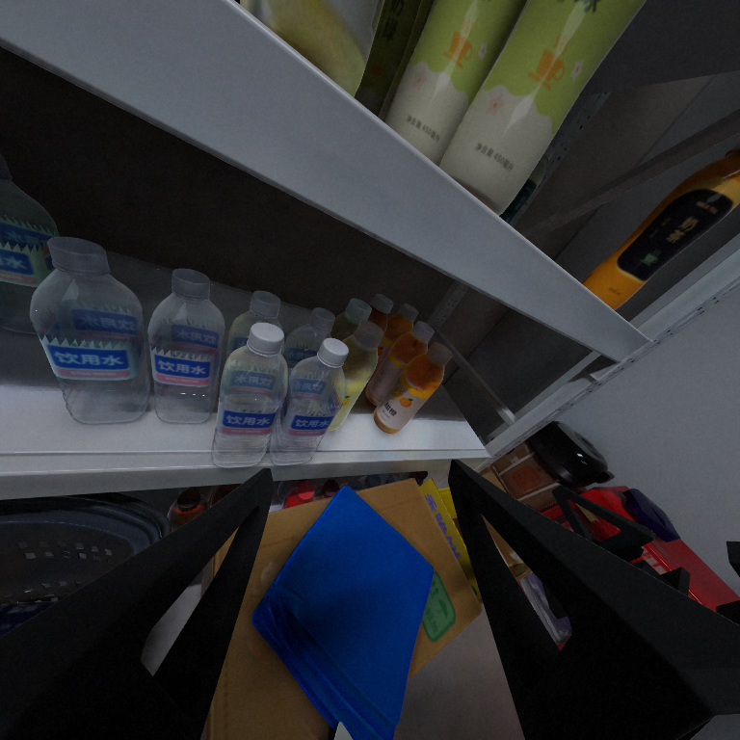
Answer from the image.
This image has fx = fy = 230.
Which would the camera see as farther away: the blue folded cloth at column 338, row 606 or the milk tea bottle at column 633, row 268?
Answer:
milk tea bottle
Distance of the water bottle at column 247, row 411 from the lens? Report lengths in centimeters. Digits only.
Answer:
23
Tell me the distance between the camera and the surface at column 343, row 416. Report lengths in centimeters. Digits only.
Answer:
38
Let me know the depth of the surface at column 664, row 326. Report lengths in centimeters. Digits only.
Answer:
36
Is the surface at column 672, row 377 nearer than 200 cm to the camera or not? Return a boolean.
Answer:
true
